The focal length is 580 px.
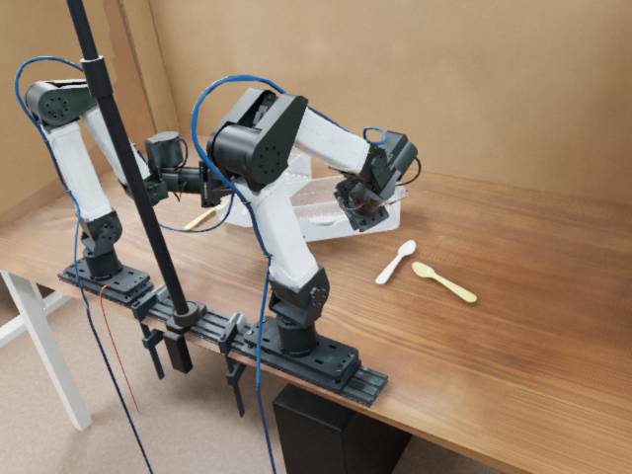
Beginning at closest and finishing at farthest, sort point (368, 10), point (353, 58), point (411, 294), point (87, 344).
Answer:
1. point (411, 294)
2. point (368, 10)
3. point (353, 58)
4. point (87, 344)

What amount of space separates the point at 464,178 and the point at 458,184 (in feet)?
0.123

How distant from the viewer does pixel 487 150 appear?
1.443m

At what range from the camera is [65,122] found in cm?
102.1

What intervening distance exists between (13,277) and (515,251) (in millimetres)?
1298

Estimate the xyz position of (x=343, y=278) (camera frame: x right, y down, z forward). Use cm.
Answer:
(5.6, 8.7, 119.0)

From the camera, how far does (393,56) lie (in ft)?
4.792

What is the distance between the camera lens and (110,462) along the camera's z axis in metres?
1.766

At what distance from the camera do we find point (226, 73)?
1.796 meters

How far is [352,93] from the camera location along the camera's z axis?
1.583 meters

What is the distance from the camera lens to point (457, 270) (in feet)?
3.854

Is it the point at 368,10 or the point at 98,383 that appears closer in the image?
the point at 368,10

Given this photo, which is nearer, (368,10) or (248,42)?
(368,10)

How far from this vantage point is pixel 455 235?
1285mm

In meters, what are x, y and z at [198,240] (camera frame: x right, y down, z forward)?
(-0.282, 0.008, 1.387)

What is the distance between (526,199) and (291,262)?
2.533 feet

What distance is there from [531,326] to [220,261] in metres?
0.667
